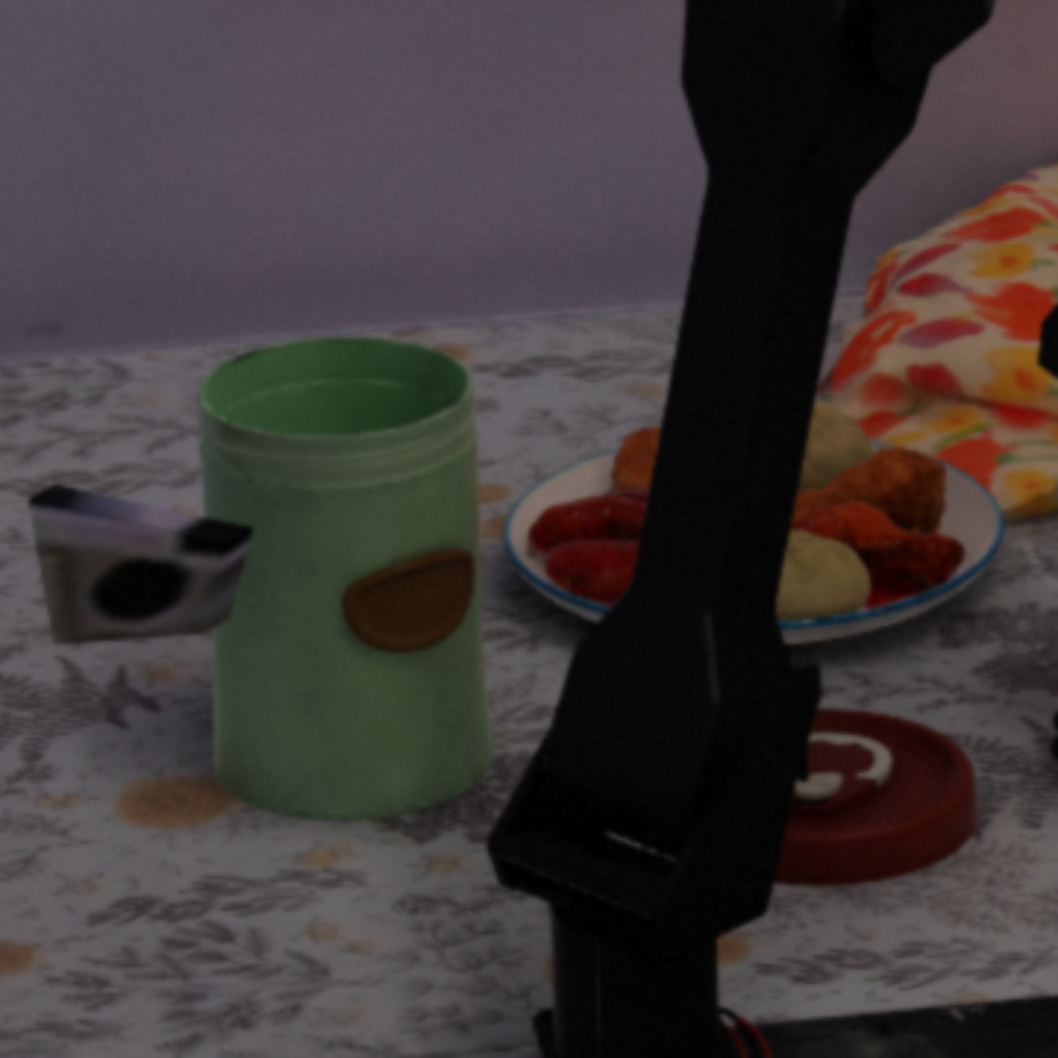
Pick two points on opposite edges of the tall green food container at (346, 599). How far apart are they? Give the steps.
True size: about 18.8 cm
Edges: (333, 338), (357, 819)
Size in the image = sqrt((357 - 333)^2 + (819 - 338)^2) = 482 px
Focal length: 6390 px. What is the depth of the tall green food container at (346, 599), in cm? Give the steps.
Depth = focal length * true size / size in the image = 6390 * 18.8 / 482 = 249.2 cm
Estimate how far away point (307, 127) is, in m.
2.905
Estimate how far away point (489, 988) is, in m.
2.299
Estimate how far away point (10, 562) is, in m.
2.670
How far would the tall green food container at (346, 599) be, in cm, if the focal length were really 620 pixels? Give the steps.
Depth = focal length * true size / size in the image = 620 * 18.8 / 482 = 24.2 cm
